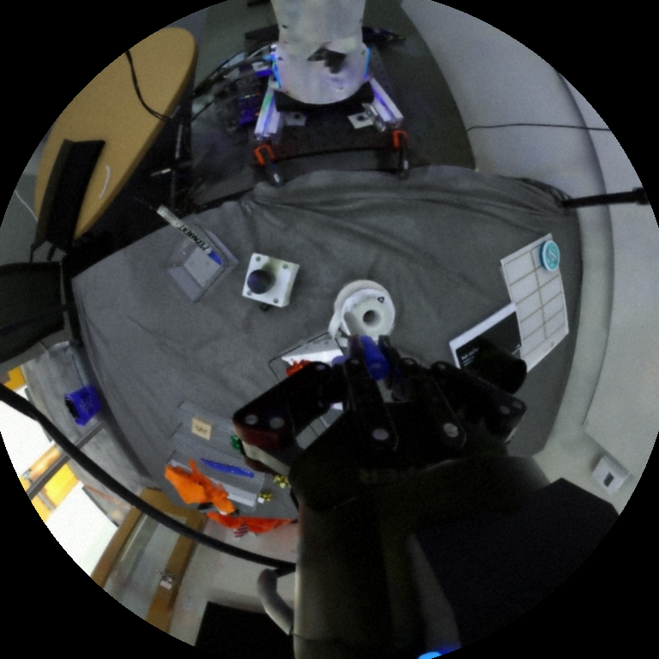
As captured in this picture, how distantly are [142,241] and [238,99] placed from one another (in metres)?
0.37

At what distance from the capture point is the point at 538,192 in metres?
0.36

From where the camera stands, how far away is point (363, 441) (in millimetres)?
68

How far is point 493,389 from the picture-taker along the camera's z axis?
9.6cm

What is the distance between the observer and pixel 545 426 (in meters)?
0.55

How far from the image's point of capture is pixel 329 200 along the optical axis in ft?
1.21

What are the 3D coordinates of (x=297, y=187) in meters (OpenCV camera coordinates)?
(-0.053, -0.235, 0.343)

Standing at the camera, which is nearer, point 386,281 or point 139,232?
point 386,281

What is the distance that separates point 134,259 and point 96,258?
0.60 metres

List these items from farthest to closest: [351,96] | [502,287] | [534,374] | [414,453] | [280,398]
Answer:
[534,374]
[502,287]
[351,96]
[280,398]
[414,453]

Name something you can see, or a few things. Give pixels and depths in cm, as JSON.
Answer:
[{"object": "clear container", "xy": [239, 498], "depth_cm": 49.0}, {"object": "emergency stop box", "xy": [281, 275], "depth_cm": 36.3}, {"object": "clear bin", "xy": [188, 283], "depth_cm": 36.4}, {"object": "white label sheet", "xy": [534, 294], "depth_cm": 42.6}, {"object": "orange cloth", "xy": [190, 490], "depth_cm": 42.3}]

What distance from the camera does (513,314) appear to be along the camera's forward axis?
1.400 ft

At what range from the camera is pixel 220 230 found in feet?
1.28

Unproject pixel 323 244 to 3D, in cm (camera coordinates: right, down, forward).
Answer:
(-1.0, -15.3, 40.7)

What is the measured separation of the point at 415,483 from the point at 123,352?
2.295ft

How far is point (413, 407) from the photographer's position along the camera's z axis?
0.09 meters

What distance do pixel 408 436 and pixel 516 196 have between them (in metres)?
0.60

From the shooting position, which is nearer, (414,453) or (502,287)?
(414,453)
